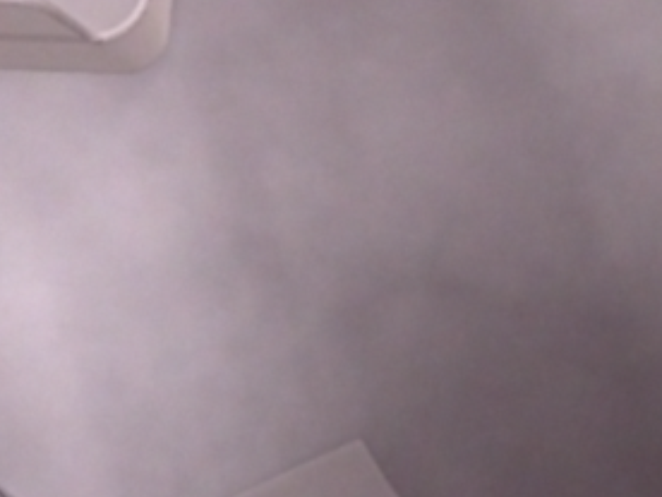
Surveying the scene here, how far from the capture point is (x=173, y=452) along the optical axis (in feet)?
0.79

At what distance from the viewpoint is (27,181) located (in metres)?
0.25

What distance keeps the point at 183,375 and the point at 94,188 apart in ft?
0.28

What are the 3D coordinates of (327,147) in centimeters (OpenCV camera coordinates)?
(-0.4, -3.8, 25.6)

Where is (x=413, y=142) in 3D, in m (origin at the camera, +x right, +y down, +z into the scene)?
(0.027, -0.039, 0.258)

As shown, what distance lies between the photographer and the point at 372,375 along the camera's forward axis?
249 mm

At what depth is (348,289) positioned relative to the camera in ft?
0.82

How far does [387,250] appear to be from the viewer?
254 millimetres

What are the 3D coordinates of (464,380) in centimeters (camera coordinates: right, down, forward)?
(4.6, 5.1, 25.2)

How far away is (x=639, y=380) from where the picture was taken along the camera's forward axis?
10.09 inches

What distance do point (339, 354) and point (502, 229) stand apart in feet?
0.25

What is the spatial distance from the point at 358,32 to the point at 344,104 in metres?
0.03

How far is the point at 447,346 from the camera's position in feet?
0.83

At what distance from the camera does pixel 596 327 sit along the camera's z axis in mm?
257

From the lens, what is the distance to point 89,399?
240mm
